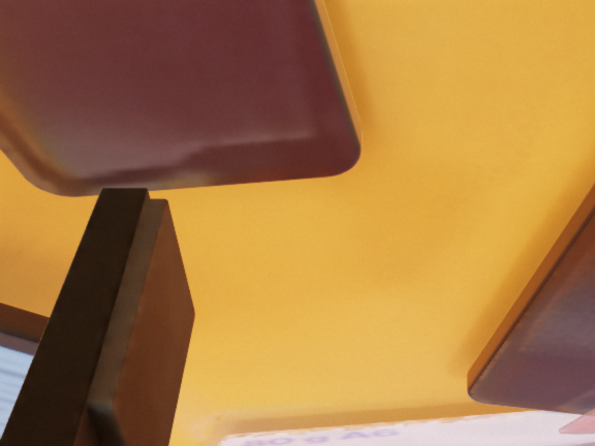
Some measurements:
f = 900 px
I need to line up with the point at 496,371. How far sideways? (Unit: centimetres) 2.3 cm right.
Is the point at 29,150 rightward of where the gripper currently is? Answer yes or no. No.
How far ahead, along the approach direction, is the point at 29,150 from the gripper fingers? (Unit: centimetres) About 4.7 cm.
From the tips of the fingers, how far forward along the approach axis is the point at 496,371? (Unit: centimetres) About 6.2 cm.
